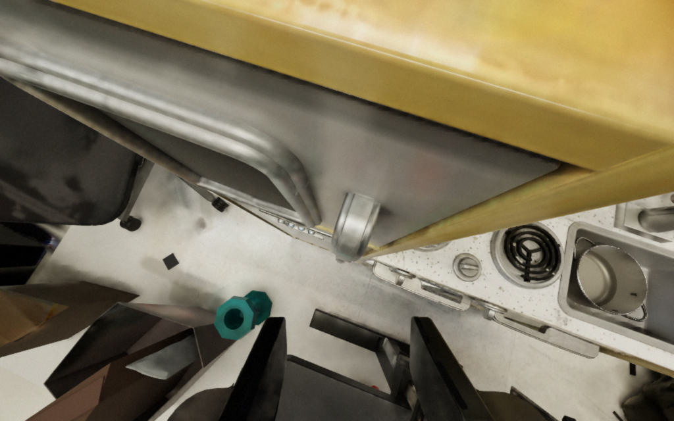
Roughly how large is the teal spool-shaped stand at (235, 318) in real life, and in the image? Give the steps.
Actual size ≈ 23.7 cm
Edge pixels: (218, 332), (267, 294)
Size in the image = √((267 − 218)² + (332 − 294)²) = 62 px
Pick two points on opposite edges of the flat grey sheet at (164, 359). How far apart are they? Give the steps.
Actual size ≈ 7.1 cm
Edge pixels: (160, 350), (171, 375)
Size in the image = √((171 − 160)² + (375 − 350)²) = 27 px
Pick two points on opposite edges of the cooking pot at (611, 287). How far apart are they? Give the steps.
Actual size ≈ 12.8 cm
Edge pixels: (602, 310), (620, 248)
Size in the image = √((620 − 602)² + (310 − 248)²) = 65 px
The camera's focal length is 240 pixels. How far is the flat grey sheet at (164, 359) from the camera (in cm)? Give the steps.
Distance from the camera = focal length × actual size ÷ size in the image = 240 × 7.1 ÷ 27 = 63.1 cm
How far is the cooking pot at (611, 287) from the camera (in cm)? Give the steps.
Distance from the camera = focal length × actual size ÷ size in the image = 240 × 12.8 ÷ 65 = 47.3 cm
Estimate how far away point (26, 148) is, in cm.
60.2
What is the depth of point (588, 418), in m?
0.887
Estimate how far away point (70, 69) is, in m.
0.092
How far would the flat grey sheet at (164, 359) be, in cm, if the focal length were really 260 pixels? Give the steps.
Distance from the camera = focal length × actual size ÷ size in the image = 260 × 7.1 ÷ 27 = 68.4 cm
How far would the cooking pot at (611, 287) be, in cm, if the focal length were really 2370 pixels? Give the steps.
Distance from the camera = focal length × actual size ÷ size in the image = 2370 × 12.8 ÷ 65 = 466.7 cm
